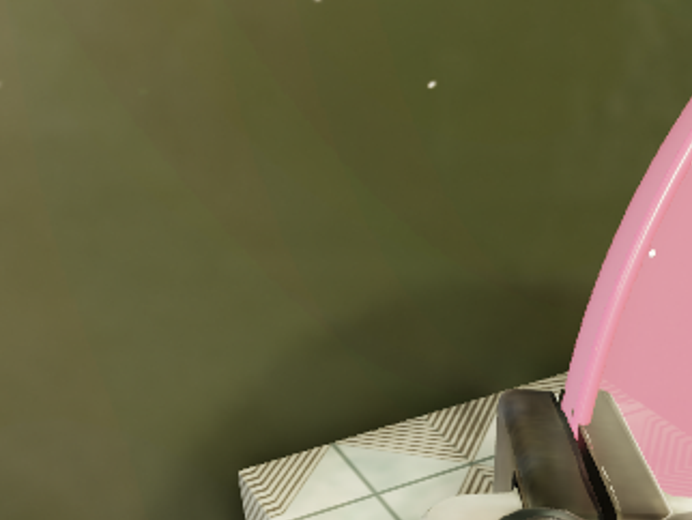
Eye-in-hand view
> distance from camera to pixel [450, 377]? Answer in a sentence.
Pixel [450, 377] sits 35.8cm from the camera.
> Estimate how far from the lens pixel [370, 224] is. Answer in a sentence.
In camera coordinates, pixel [370, 224] has a depth of 33.5cm.
> Estimate depth: pixel [344, 91]. Answer in a sentence.
Looking through the camera, pixel [344, 91] is about 32.2cm away.
> Could you estimate how far pixel [521, 33] is from the camera? Answer in a sentence.
The z-distance from the camera to pixel [521, 33] is 33.6cm.
> Estimate, in the real 3D scene, the distance from pixel [521, 33] to pixel [370, 224]. Answer in a sentence.
The actual distance between pixel [521, 33] and pixel [370, 224] is close to 6.6cm.
> I'd like the distance from the camera to pixel [37, 319]. Answer in a sentence.
From the lens, pixel [37, 319] is about 30.8cm away.
